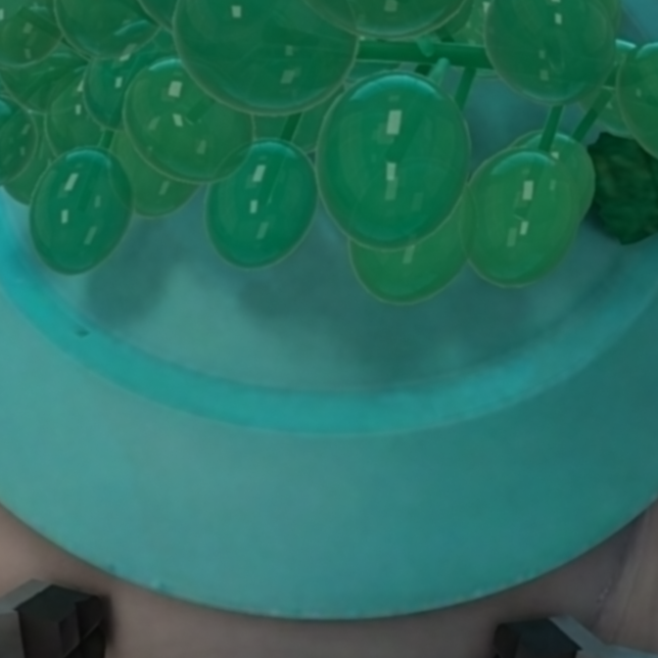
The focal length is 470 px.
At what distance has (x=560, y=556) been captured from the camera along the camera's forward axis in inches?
2.63

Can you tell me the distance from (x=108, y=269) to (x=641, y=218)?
0.110 meters

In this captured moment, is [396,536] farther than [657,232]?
No

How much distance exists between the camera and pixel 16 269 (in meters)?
0.082

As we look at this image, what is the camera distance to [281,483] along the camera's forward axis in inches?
2.75

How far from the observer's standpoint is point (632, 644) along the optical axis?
0.075 metres

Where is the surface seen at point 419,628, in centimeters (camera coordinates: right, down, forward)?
(1.8, 5.7, 7.7)

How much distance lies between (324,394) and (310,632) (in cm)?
4.6

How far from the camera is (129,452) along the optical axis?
0.070 metres

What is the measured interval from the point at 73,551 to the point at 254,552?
32 mm

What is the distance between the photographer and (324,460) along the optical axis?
71 millimetres

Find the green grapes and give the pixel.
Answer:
(146, 81)

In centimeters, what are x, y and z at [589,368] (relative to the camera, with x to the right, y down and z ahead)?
(4.7, 0.6, 7.6)

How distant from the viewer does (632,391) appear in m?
0.075

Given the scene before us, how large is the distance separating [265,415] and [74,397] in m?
0.033

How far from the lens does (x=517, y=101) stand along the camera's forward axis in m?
0.096

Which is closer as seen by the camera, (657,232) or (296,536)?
(296,536)
